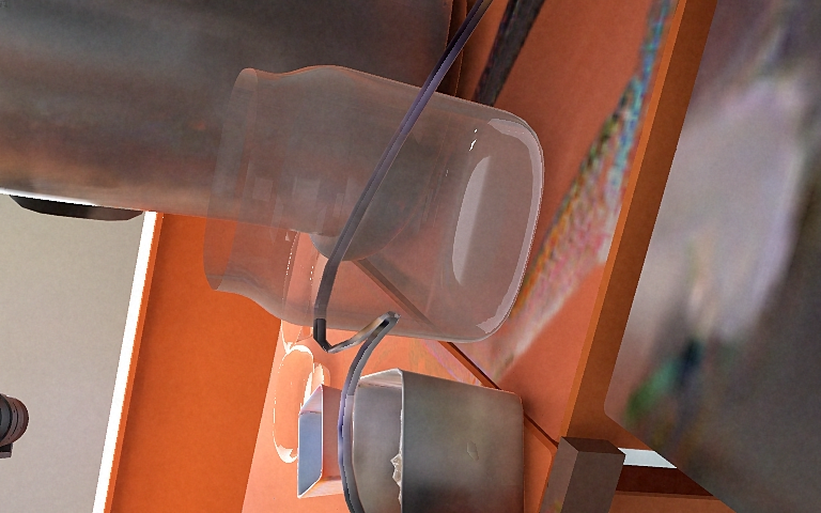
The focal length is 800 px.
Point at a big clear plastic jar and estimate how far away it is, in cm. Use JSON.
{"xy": [309, 247], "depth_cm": 44.9}
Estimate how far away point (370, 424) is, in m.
0.531
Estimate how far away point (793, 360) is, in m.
0.308
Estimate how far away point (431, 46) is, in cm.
61.2
